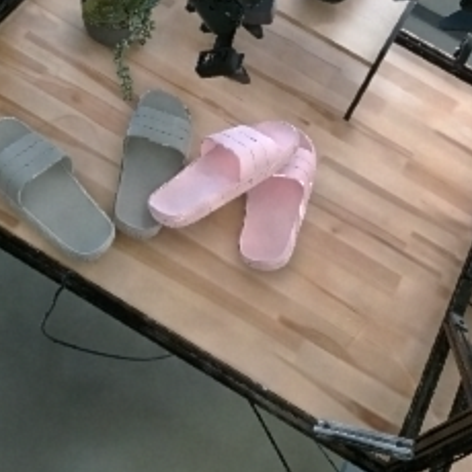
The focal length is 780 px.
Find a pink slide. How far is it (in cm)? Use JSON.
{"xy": [263, 150], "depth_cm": 111.5}
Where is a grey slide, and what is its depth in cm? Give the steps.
Position in the image: (89, 232)
Endpoints: (21, 215), (71, 161)
Apparent span = √((71 − 21)² + (215 − 161)²) = 74 px
True span ≈ 10.7 cm
Depth = focal length × true span ÷ apparent span = 780 × 10.7 ÷ 74 = 112.8 cm
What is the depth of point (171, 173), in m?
1.174
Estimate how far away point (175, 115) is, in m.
1.233
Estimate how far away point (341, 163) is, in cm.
128.4
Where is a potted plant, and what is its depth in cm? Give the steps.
Position in the image: (103, 17)
Endpoints: (82, 17), (157, 5)
Apparent span = √((157 − 82)² + (17 − 5)²) = 76 px
True span ≈ 12.2 cm
Depth = focal length × true span ÷ apparent span = 780 × 12.2 ÷ 76 = 125.2 cm
